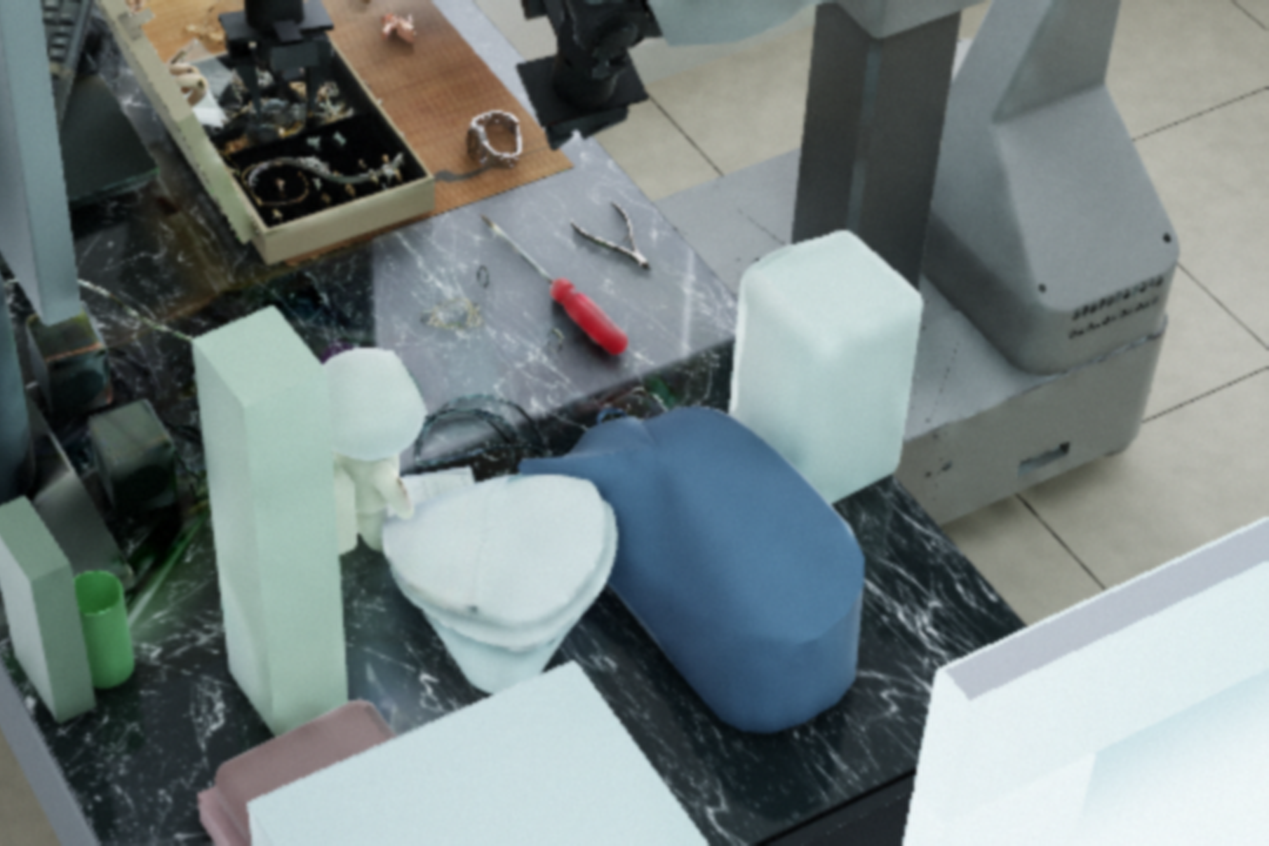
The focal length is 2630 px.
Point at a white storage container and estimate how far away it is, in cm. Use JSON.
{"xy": [790, 381], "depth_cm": 216.3}
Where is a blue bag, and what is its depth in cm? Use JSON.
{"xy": [767, 595], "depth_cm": 205.9}
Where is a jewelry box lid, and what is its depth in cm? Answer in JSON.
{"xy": [113, 10], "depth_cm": 242.2}
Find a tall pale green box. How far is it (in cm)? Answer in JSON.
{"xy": [264, 466], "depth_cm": 188.6}
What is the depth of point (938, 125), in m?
2.987
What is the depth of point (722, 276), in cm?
322.1
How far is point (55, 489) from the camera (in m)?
2.268
